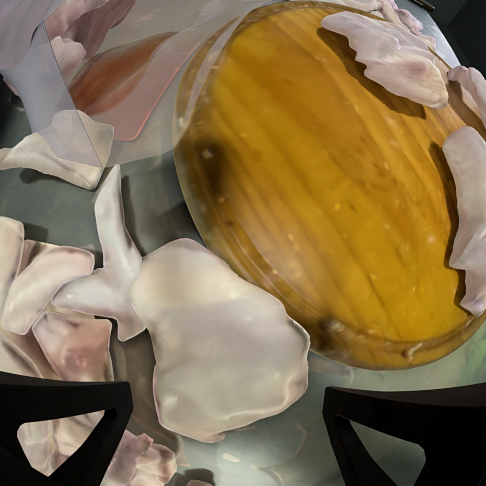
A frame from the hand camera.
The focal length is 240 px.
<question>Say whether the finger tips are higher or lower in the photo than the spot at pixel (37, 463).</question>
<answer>higher</answer>
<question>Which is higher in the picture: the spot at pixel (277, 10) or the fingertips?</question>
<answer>the spot at pixel (277, 10)</answer>
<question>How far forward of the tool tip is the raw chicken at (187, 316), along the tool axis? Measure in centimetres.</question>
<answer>0.9 centimetres</answer>
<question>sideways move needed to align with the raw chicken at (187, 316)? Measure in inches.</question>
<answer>left 0.6 inches</answer>
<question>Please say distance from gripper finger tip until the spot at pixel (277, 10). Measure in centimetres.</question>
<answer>25.0 centimetres</answer>
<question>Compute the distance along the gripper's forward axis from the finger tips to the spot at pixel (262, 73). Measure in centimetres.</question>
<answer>1.4 centimetres</answer>
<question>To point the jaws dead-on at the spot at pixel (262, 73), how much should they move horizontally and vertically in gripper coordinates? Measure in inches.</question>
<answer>right 0.7 inches, up 6.4 inches</answer>
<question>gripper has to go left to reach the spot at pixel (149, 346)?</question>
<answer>yes</answer>
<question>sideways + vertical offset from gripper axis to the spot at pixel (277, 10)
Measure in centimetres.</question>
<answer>right 3.4 centimetres, up 24.8 centimetres</answer>
